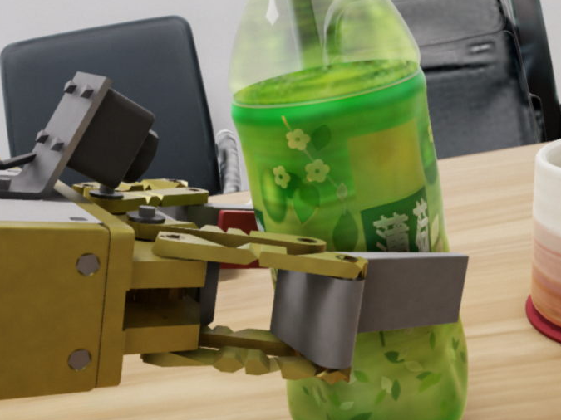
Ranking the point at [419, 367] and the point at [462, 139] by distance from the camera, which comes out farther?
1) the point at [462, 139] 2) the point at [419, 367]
1)
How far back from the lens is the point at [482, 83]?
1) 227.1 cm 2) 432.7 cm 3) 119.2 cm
3)
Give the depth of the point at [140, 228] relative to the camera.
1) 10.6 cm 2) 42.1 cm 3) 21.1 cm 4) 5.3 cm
3)
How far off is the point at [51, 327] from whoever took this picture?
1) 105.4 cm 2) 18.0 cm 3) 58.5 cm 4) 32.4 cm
2)
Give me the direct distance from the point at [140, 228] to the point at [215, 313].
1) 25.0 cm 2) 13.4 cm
1)
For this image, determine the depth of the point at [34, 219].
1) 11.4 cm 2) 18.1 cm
2)
